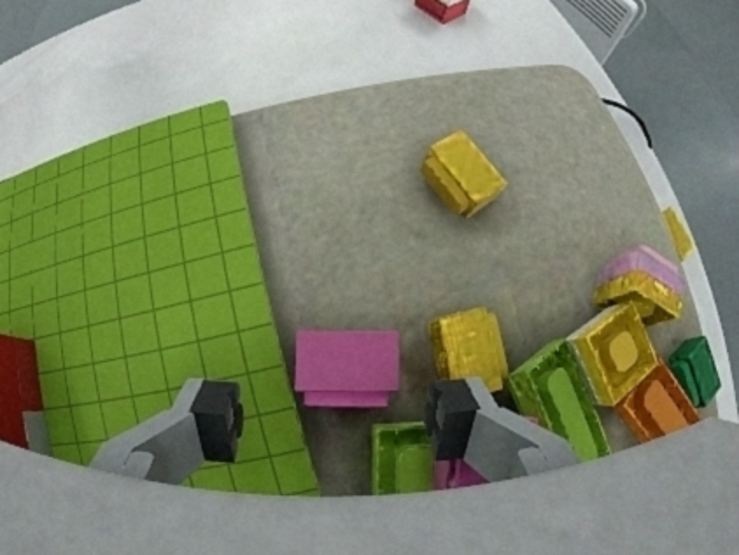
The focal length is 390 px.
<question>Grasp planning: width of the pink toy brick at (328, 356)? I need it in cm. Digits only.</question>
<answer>3.2</answer>
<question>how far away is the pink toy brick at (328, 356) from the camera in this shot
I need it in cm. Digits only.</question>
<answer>11.7</answer>
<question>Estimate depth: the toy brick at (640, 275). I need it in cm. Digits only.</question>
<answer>12.2</answer>
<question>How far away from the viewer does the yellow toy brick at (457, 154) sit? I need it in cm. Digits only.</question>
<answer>15.7</answer>
